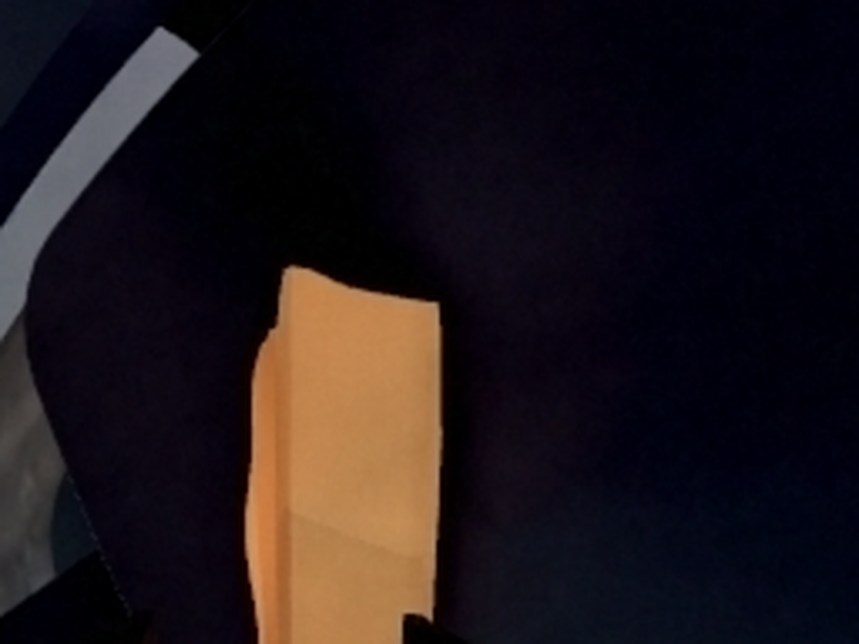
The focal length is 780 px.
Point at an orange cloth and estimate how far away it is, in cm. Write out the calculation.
Pixel: (317, 548)
Edge pixels: (245, 535), (436, 545)
Size in pixels = sqrt((436 - 245)**2 + (545 - 535)**2) = 191 px
Actual size ~ 7.3 cm
Distance = focal length * actual size / size in pixels = 780 * 7.3 / 191 = 29.8 cm
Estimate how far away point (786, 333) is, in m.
0.213
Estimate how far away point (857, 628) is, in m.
0.212
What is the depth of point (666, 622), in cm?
25.2
